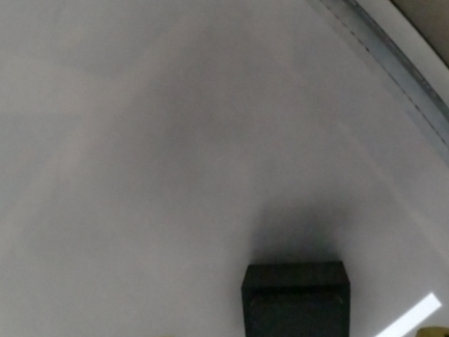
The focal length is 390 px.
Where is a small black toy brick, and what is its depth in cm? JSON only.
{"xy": [301, 305], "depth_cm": 10.6}
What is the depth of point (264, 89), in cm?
11.9
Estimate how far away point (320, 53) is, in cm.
11.7
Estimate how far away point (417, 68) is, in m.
0.127
